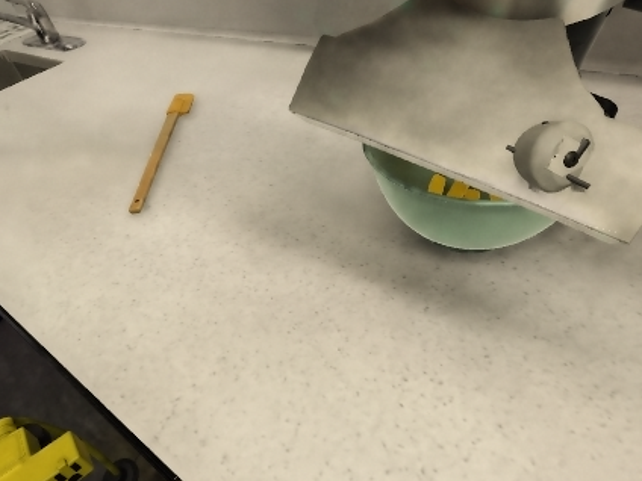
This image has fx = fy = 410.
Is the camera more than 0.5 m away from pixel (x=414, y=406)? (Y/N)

N

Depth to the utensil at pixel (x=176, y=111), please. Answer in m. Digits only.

0.579

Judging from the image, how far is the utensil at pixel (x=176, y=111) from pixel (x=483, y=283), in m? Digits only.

0.479

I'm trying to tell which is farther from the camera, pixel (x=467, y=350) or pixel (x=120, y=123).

pixel (x=120, y=123)

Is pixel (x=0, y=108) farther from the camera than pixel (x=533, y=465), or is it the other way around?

pixel (x=0, y=108)

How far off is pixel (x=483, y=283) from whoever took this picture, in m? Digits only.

0.312

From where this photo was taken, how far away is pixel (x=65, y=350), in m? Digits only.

0.308

